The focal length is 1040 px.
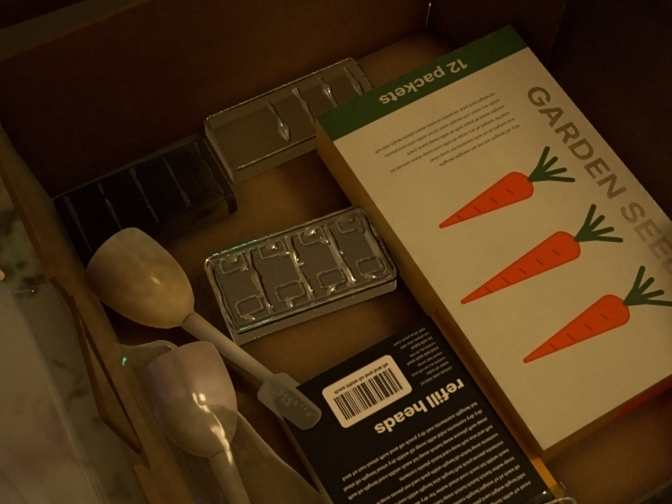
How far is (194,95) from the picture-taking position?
0.514 meters

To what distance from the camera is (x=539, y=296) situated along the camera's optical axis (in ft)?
1.470

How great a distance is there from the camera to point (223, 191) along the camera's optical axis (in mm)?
500

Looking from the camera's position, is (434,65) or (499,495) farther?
(434,65)

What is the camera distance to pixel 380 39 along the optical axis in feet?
1.817

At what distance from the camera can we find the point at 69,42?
0.449m

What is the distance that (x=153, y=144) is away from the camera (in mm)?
526

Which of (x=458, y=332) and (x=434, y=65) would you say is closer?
(x=458, y=332)

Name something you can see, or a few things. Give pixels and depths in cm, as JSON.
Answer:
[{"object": "white box", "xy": [608, 264], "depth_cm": 45.5}, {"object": "clear rectangular container", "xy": [275, 128], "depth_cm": 52.3}, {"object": "dark blade dispenser", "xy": [136, 194], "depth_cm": 50.0}, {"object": "clear blade tray", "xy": [247, 292], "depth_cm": 47.3}, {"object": "small black carton", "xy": [392, 486], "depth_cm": 42.1}]

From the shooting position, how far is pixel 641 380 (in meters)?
0.430

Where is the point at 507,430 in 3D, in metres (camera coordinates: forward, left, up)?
(0.431, -0.071, -0.074)

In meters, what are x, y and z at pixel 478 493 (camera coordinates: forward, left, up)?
(0.418, -0.057, -0.098)

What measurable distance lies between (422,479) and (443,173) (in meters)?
0.141

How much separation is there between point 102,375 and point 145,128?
169 millimetres

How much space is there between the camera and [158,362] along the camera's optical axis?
0.435 m

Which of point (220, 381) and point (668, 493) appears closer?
point (668, 493)

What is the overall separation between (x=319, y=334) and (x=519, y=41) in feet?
0.574

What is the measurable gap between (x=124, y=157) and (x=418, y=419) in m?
0.202
